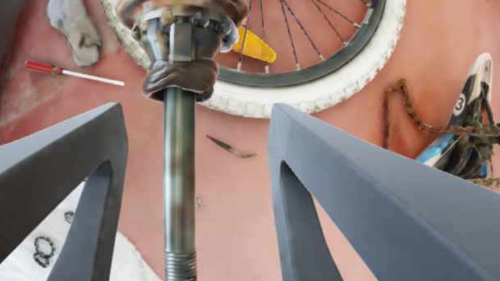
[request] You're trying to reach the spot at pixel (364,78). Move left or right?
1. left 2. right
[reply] 2
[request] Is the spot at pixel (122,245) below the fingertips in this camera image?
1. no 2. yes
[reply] 2
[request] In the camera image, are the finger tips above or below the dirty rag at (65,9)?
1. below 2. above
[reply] 1
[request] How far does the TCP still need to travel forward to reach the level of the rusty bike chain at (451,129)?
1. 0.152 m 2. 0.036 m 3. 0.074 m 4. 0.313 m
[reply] 1
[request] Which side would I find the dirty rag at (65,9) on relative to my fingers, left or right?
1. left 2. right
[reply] 1
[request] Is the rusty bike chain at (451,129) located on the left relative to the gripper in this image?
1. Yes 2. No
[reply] 2
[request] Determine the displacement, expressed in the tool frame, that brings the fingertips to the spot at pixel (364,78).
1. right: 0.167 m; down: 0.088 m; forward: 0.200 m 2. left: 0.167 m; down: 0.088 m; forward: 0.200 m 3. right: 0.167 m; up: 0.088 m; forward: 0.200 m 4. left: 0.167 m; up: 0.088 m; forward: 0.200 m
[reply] 1
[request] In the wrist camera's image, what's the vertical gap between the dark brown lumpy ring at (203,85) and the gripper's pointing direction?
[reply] Up: 0.005 m
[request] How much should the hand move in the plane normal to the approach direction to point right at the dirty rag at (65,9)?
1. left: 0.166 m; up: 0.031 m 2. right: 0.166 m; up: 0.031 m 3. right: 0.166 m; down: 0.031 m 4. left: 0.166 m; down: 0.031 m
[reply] 4
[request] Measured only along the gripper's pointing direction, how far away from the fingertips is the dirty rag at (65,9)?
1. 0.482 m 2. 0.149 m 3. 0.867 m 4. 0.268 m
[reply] 4
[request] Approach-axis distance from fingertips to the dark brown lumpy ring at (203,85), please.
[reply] 0.011 m
